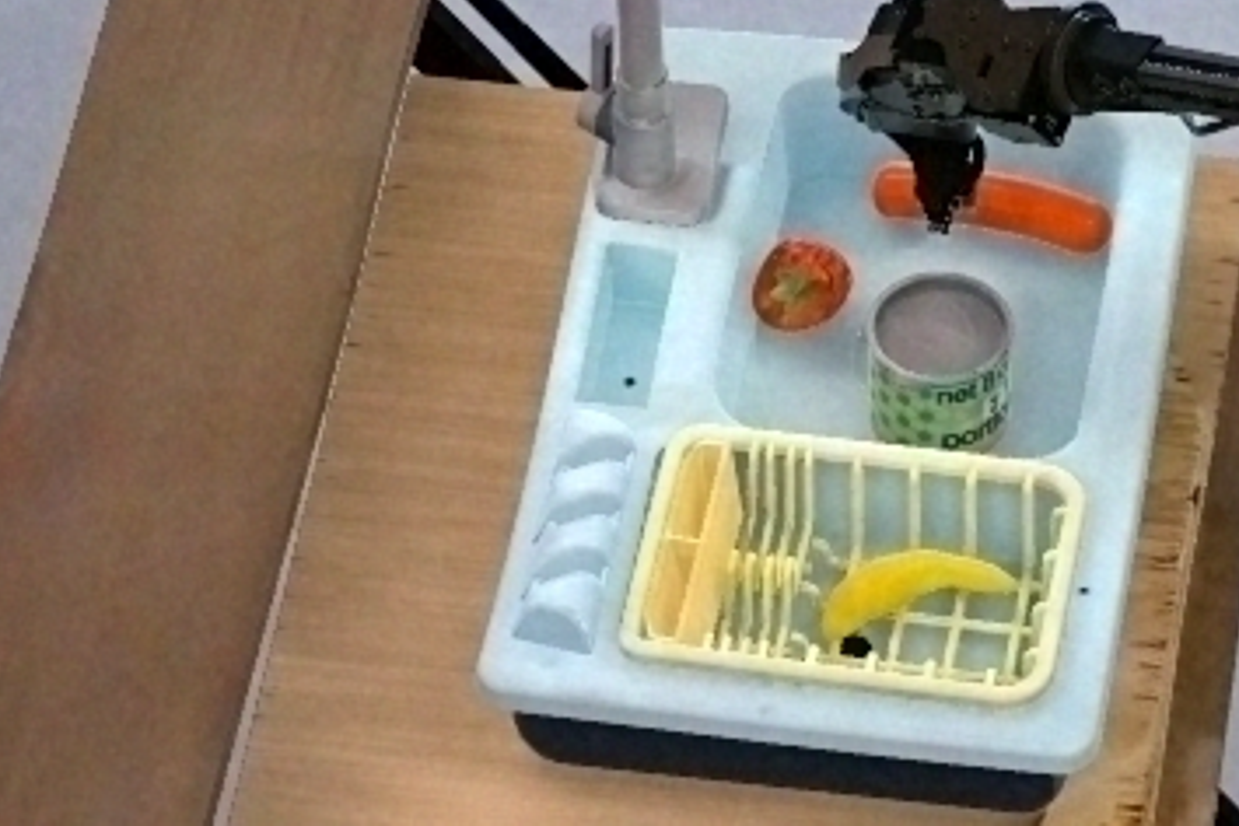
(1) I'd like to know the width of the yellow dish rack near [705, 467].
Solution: 0.18 m
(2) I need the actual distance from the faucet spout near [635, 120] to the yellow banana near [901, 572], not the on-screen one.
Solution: 0.24 m
